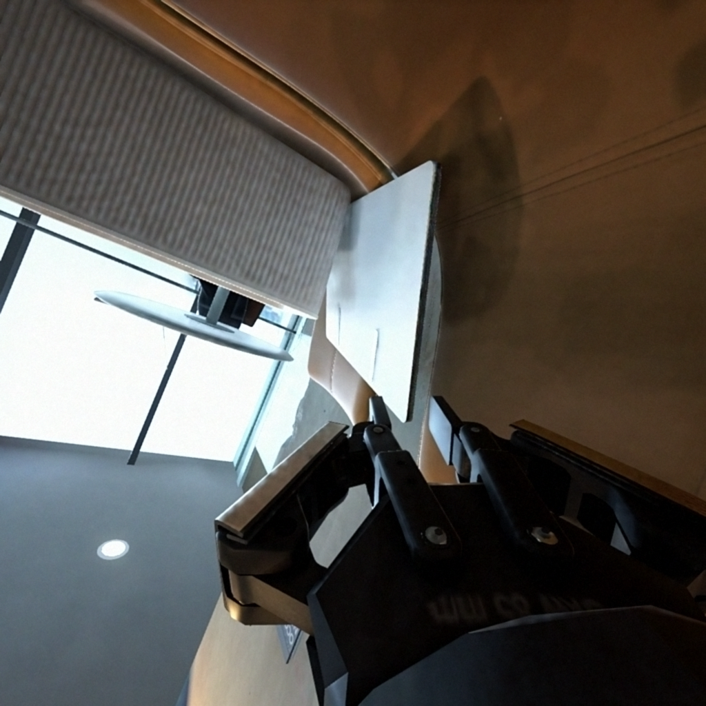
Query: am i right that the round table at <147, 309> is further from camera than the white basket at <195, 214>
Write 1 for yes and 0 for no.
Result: 1
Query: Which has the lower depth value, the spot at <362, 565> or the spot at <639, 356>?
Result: spot at <362, 565>
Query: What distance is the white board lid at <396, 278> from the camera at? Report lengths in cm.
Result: 24.2
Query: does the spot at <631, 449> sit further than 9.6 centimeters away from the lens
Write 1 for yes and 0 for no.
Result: 1
